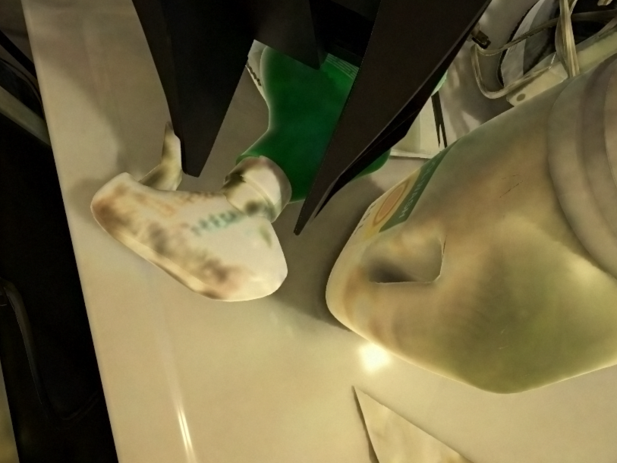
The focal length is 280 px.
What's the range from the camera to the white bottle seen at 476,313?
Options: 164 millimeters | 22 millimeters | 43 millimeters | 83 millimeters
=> 83 millimeters
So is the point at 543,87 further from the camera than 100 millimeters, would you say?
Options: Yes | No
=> Yes
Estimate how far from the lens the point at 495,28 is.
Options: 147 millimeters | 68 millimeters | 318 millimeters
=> 318 millimeters
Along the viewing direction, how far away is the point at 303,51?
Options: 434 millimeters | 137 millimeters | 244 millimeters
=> 137 millimeters
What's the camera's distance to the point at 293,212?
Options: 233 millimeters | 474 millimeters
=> 233 millimeters
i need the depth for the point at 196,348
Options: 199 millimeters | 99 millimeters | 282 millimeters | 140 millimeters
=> 199 millimeters
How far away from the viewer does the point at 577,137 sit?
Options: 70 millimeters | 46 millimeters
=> 70 millimeters
